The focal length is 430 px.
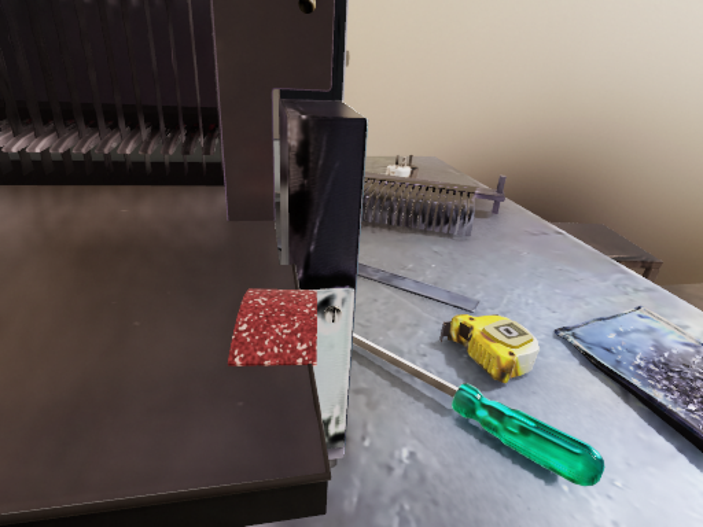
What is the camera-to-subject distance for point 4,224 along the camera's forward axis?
0.684ft

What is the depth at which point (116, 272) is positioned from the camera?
17.3 cm

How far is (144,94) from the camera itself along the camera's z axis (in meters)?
0.314

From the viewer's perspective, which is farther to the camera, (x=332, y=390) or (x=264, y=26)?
(x=332, y=390)

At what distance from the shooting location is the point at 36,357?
4.91 inches

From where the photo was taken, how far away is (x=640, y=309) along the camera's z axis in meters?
0.414

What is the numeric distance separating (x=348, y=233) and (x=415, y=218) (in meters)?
0.415

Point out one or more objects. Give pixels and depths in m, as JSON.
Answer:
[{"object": "green screwdriver", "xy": [526, 430], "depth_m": 0.265}, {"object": "grey ruler", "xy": [468, 303], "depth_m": 0.430}, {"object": "yellow tape measure", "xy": [504, 347], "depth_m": 0.332}]

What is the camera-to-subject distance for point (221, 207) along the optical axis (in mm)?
248

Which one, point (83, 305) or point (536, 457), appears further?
point (536, 457)

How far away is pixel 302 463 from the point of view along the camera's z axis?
98 mm

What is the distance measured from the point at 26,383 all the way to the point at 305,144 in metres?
0.118

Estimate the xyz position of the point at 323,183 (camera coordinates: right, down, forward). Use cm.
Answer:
(-1.2, -3.3, 17.8)

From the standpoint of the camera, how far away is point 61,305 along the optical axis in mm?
149

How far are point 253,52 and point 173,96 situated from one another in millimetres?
152

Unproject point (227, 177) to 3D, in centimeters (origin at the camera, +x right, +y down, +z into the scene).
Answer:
(-6.3, -4.4, 21.9)

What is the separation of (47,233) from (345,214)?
0.462 ft

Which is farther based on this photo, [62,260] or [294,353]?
[62,260]
